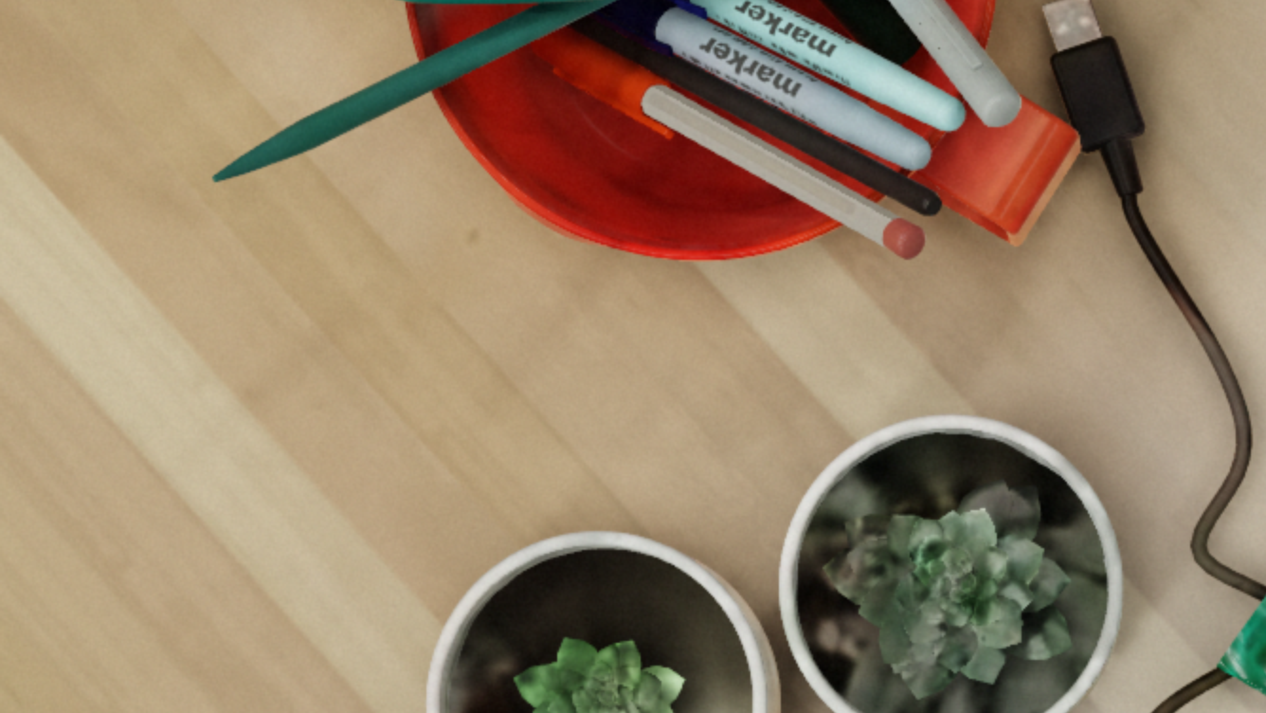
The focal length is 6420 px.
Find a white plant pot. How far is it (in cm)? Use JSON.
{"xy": [912, 530], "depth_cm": 150.3}
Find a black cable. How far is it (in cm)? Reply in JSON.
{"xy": [1107, 88], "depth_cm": 156.3}
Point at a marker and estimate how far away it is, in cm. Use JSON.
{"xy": [806, 99], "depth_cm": 150.1}
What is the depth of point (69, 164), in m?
1.579
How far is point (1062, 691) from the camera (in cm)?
151.5
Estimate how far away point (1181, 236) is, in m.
1.569
